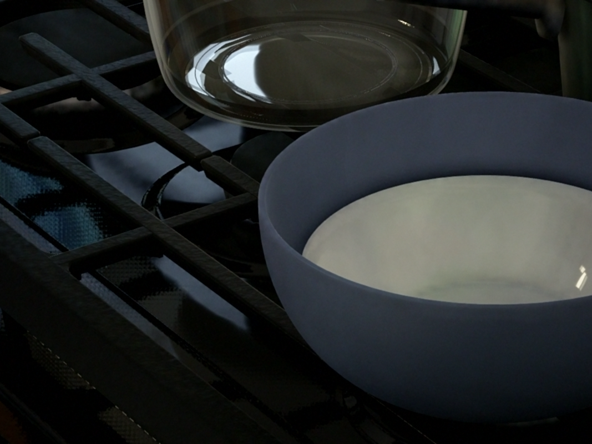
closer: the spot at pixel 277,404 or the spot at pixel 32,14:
spot at pixel 277,404
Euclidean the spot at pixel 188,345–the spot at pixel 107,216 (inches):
5.0
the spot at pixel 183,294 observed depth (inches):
42.7
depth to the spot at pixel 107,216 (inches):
45.3
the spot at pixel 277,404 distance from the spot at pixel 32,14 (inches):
16.5
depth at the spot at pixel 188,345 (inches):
41.1
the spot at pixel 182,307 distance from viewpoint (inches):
42.3
